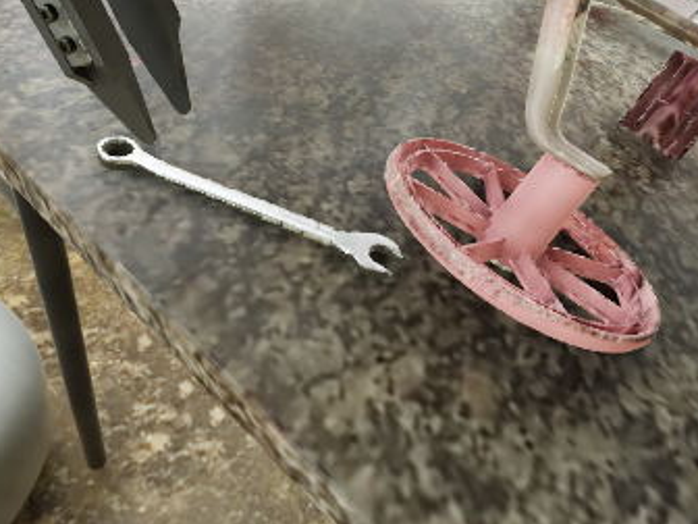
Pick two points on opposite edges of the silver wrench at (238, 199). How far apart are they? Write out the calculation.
Real size ≈ 13.1 cm
Opposite edges: (99, 142), (369, 253)
Size in pixels = √((369 − 99)² + (253 − 142)²) = 292 px
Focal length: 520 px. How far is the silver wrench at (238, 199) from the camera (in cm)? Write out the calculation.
Depth = focal length × real size / size in pixels = 520 × 13.1 / 292 = 23.3 cm
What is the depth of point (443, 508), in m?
0.161
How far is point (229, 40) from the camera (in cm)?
33.4
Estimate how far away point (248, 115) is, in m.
0.282
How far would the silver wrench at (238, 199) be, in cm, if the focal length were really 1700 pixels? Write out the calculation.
Depth = focal length × real size / size in pixels = 1700 × 13.1 / 292 = 76.3 cm
